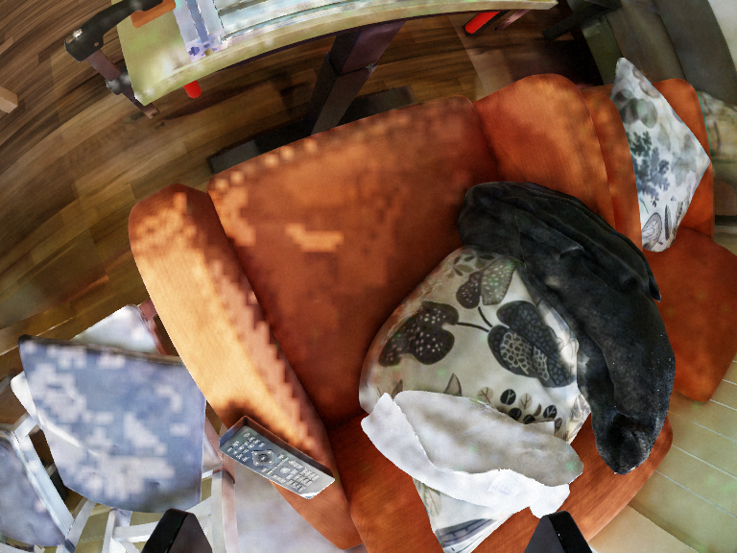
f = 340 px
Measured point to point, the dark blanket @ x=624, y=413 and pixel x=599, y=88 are 94.1 centimetres apart.
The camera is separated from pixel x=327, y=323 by 59.1 centimetres.
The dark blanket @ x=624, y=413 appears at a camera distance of 26.6 centimetres.
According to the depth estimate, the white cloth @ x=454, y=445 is 34.4 centimetres from the camera.
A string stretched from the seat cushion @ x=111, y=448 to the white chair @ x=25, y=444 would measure 37.0 centimetres.
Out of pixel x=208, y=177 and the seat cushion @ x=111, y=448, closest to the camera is the seat cushion @ x=111, y=448.
